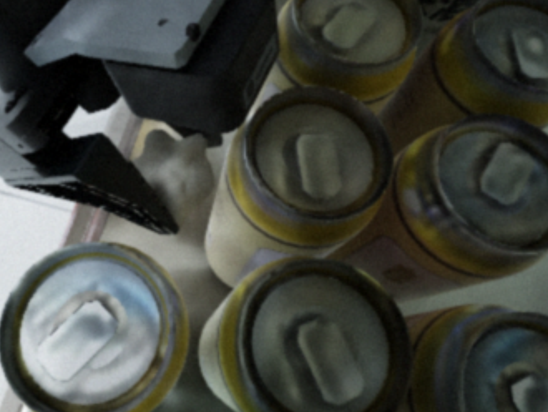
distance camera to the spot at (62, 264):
0.143 m
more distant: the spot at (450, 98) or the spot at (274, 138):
The spot at (450, 98)
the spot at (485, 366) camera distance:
0.161 m
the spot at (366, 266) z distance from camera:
0.233 m
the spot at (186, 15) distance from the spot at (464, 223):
0.119 m
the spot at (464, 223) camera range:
0.171 m
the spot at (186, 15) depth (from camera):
0.113 m
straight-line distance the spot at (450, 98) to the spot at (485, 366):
0.114 m
